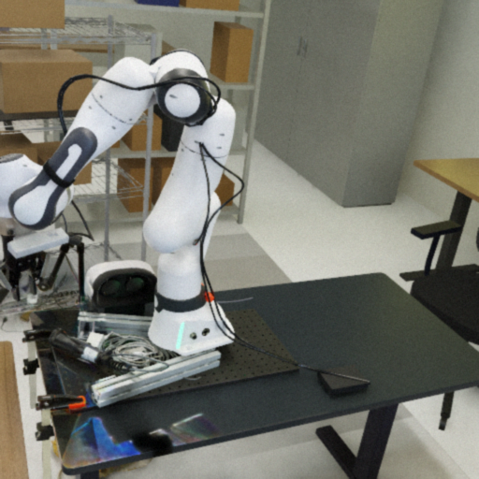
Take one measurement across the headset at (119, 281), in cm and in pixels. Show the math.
Actual span ≈ 12.5 cm
Edges: (117, 261), (123, 305)
Apparent span = √((123 - 117)² + (305 - 261)²) = 44 px
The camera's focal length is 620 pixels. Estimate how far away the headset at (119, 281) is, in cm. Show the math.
Distance from the camera = focal length × actual span / apparent span = 620 × 12.5 / 44 = 176.1 cm
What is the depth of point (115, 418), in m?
1.417
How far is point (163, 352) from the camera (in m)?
1.632
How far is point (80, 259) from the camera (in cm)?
174.9
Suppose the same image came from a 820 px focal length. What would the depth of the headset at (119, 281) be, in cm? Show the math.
Distance from the camera = focal length × actual span / apparent span = 820 × 12.5 / 44 = 233.0 cm
